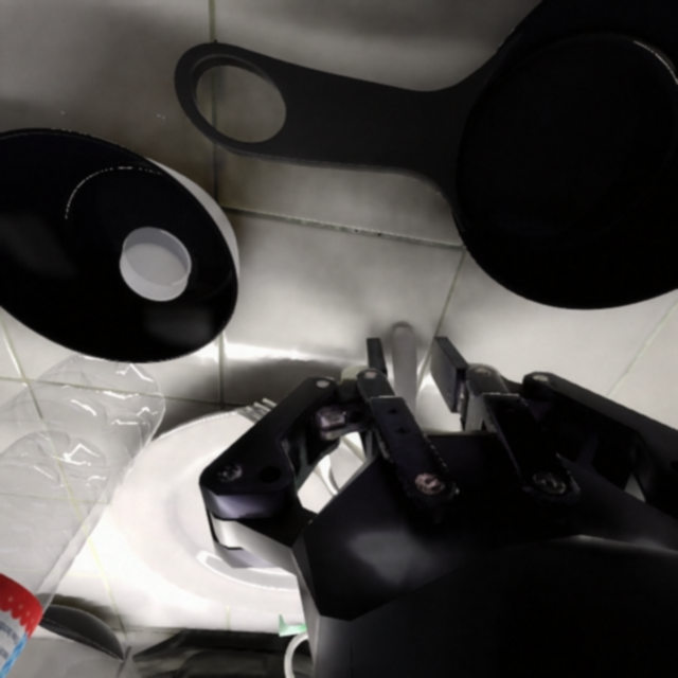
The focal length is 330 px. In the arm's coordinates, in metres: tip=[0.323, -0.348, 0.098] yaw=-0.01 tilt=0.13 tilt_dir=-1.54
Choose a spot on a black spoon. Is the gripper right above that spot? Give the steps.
Black spoon: at (85, 628)
Going straight down, the gripper lands at: (402, 347)
Gap right in the image ≈ -0.282 m
Gap up in the image ≈ -0.283 m
Image right, in the arm's axes = (cos(yaw), sin(yaw)) = (cos(-0.01), sin(-0.01)) = (1.000, -0.010)
Image up, in the arm's axes = (-sin(yaw), cos(yaw)) = (0.010, 1.000)
Move = gap right * image right + gap up * image up = -0.282 * (1.000, -0.010) + (-0.283) * (0.010, 1.000) = (-0.285, -0.280) m
Goal = tip + move = (0.323, -0.348) + (-0.285, -0.280) = (0.038, -0.628) m
Distance to move = sqrt((-0.285)^2 + (-0.280)^2) = 0.400 m
Lined up (within 0.02 m)? 0.400 >= 0.02, so no
